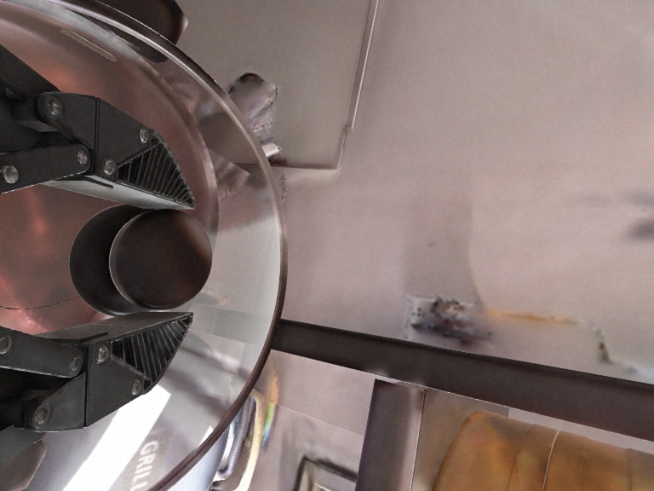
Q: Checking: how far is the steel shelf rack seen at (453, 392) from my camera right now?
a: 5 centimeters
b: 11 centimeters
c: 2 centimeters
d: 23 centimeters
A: d
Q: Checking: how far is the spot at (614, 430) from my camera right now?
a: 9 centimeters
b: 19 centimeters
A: b
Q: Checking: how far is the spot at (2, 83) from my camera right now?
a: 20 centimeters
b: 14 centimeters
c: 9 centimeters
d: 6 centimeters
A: c
